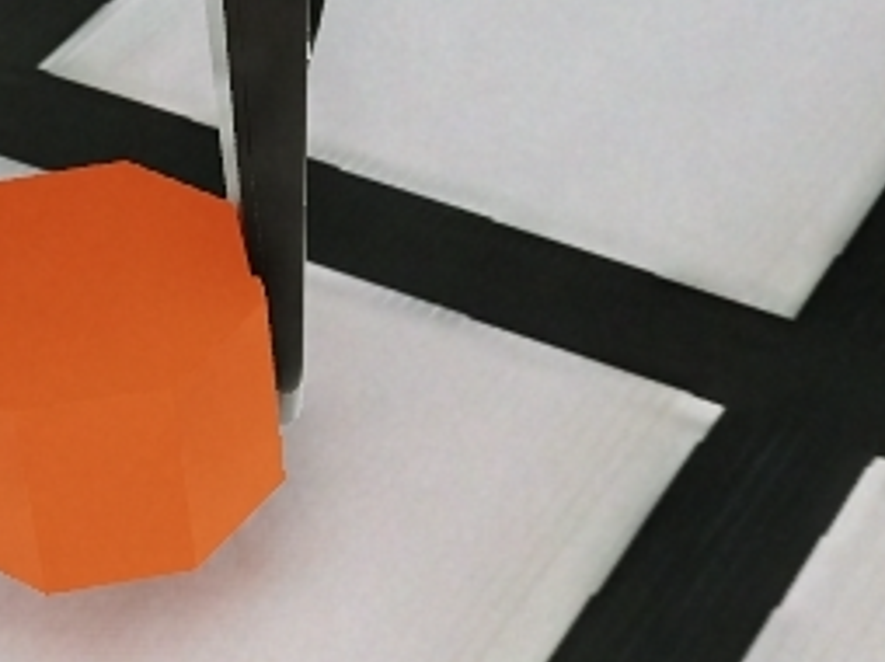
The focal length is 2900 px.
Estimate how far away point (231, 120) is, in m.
0.225
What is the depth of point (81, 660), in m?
0.242
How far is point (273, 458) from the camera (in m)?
0.237
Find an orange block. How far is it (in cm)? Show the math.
Location: (26, 364)
Endpoints: (52, 171), (121, 581)
Apparent size = sqrt((121 - 52)**2 + (581 - 171)**2) = 416 px
True size ~ 3.5 cm
Depth = focal length * true size / apparent size = 2900 * 3.5 / 416 = 24.4 cm
